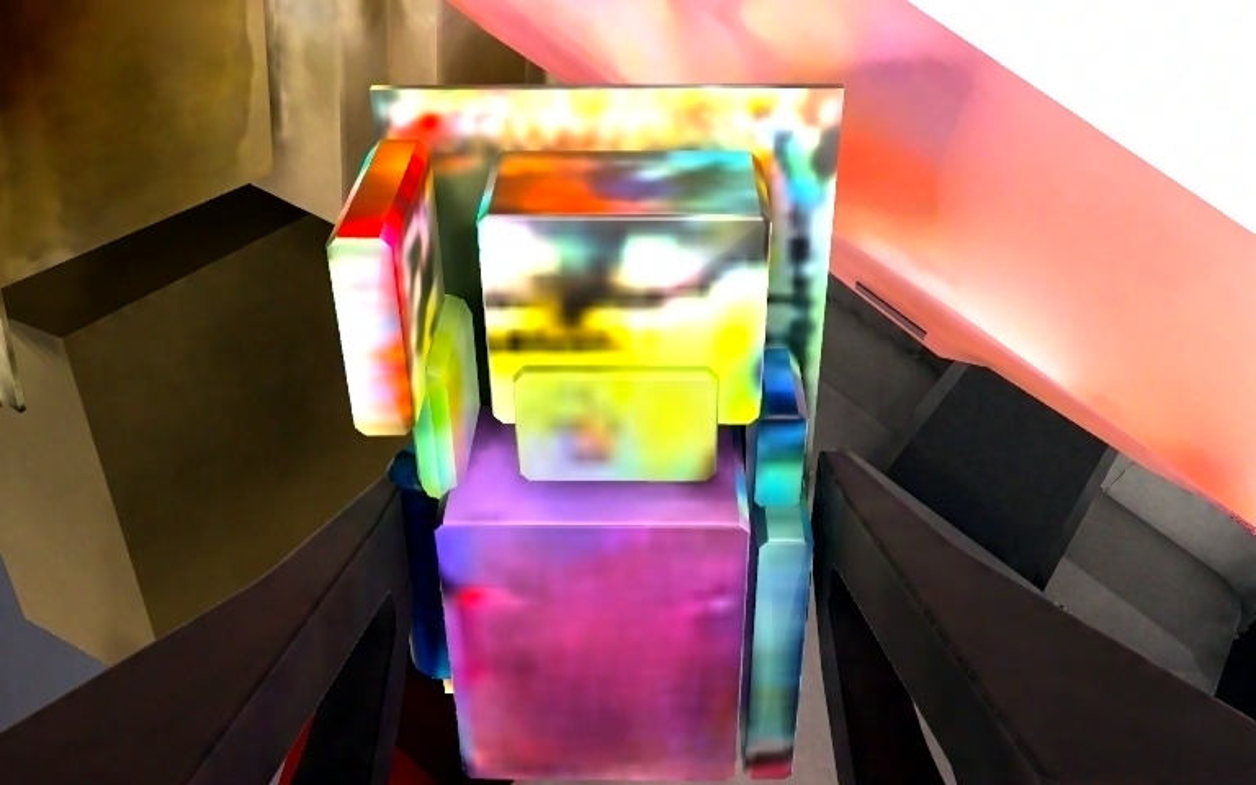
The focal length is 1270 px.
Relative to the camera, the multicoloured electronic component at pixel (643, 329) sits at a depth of 0.130 meters.
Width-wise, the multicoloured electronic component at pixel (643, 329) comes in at 0.049 meters.
